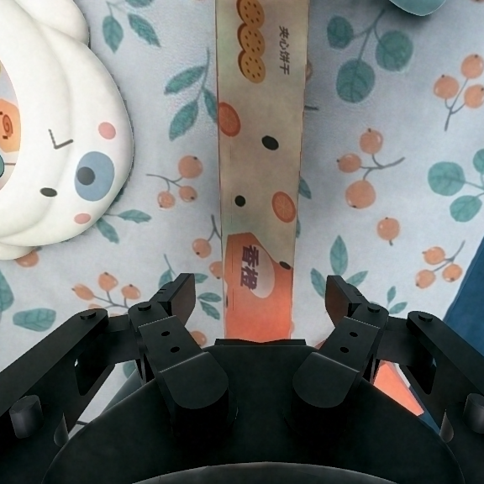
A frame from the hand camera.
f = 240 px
From the end effector fingertips to the long orange food box at (x=252, y=55) it is 13.1 centimetres.
The surface at (x=159, y=18) sits 19.6 centimetres from the camera.
For the fingers to line up with the surface at (x=159, y=18), the hand should shift 8.1 centimetres to the left.
To face the surface at (x=415, y=72) head-on, the hand should translate 13.5 centimetres to the right and 15.4 centimetres up.
Depth-wise, along the approach, the surface at (x=415, y=72) lies in front of the fingers by 9.8 centimetres.
From the wrist cam's viewpoint, getting the tool on the surface at (x=159, y=18) means going up.
